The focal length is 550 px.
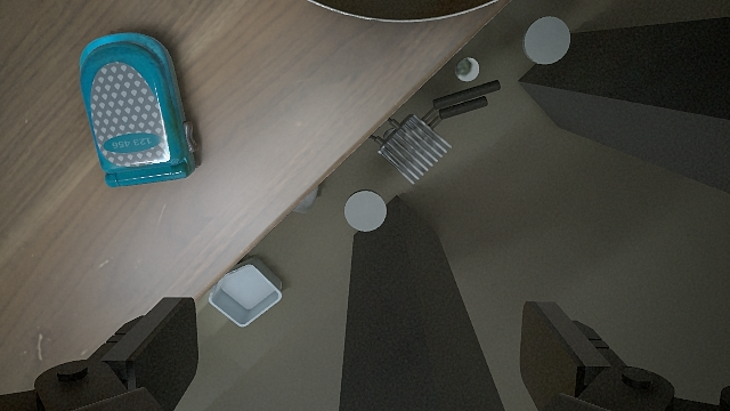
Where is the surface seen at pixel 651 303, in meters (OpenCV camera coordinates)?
(0.692, 0.235, 1.323)

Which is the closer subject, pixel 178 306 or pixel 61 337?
pixel 178 306

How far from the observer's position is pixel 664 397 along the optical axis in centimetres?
9.2

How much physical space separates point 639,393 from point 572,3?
3.957 feet

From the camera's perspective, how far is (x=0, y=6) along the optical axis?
33.0 centimetres

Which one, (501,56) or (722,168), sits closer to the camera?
(722,168)

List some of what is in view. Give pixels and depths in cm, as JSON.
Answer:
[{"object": "tub", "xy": [248, 293], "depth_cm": 131.9}, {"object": "teal rounded box", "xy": [129, 82], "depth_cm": 31.0}]

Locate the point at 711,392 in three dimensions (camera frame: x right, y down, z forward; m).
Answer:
(0.876, 0.472, 1.387)

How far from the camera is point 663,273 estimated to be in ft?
4.27

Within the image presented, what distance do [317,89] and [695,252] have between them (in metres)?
1.26

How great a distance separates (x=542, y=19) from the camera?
0.85m

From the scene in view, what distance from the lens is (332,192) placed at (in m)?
1.25

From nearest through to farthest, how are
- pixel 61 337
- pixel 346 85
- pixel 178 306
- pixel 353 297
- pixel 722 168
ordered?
pixel 178 306
pixel 346 85
pixel 61 337
pixel 722 168
pixel 353 297

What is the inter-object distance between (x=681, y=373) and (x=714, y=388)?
0.10 m

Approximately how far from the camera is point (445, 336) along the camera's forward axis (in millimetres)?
690

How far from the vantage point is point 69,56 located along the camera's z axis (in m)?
0.34

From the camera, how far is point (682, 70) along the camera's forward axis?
62.8 cm

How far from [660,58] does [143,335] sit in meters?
0.75
